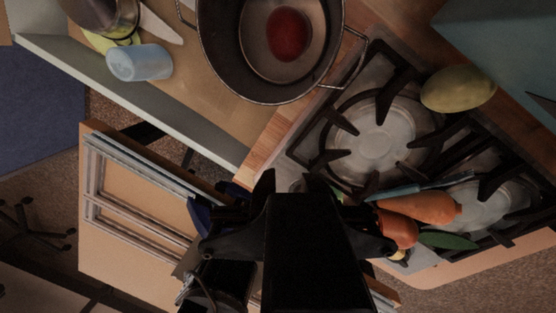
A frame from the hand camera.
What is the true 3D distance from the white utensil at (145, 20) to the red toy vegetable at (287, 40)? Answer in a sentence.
In the real scene, the white utensil at (145, 20) and the red toy vegetable at (287, 40) are separated by 246 millimetres, point to point.
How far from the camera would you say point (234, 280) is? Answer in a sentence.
The range from the camera to point (234, 280) is 270 millimetres.
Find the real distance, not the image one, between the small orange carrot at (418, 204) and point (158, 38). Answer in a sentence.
The straight-line distance between the small orange carrot at (418, 204) and point (158, 38) is 386 millimetres.
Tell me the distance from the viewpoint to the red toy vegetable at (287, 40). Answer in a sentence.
The depth of the red toy vegetable at (287, 40) is 132 millimetres.
